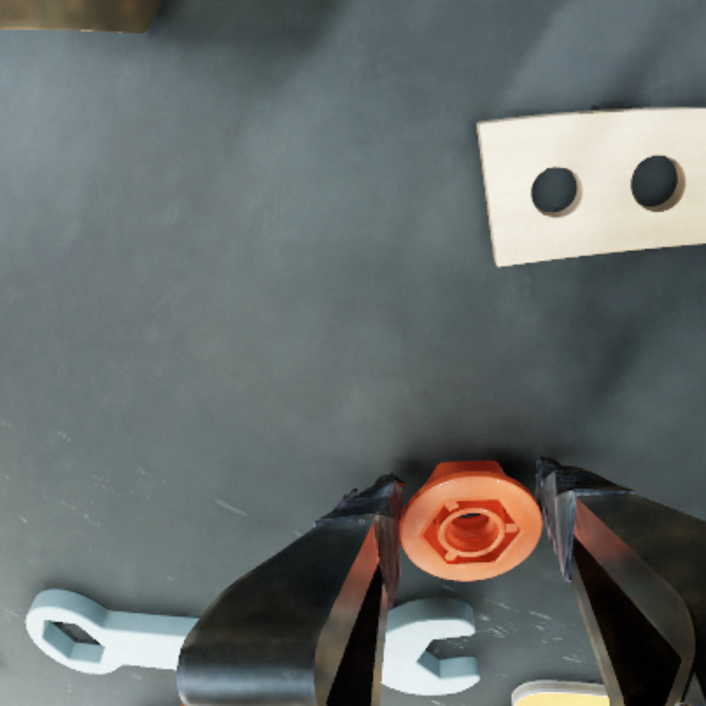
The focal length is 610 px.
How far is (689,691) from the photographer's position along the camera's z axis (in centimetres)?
6.3

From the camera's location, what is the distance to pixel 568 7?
0.328 feet

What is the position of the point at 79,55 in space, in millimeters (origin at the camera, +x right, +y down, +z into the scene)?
(-59, -63, 110)

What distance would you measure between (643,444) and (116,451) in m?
0.140

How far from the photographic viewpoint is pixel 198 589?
0.584ft

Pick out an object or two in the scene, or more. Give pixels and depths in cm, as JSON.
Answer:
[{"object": "red nut", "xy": [449, 547], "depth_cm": 13.8}, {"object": "short strip", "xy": [610, 218], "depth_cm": 11.3}]

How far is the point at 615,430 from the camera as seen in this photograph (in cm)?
14.2

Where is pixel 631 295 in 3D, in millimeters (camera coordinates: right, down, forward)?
(62, -14, 125)

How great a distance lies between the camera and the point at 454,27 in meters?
0.104

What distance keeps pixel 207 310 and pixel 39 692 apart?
213 mm

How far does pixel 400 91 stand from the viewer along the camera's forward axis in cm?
11.1

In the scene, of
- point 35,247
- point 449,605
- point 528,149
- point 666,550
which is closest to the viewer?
point 666,550

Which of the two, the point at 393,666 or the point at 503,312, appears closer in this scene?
the point at 503,312

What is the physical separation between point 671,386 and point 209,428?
0.381 ft

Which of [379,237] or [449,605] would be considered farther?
[449,605]

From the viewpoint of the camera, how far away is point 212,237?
127 mm

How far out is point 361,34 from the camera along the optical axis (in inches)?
4.19

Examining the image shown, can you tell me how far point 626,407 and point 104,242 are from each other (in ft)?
0.426
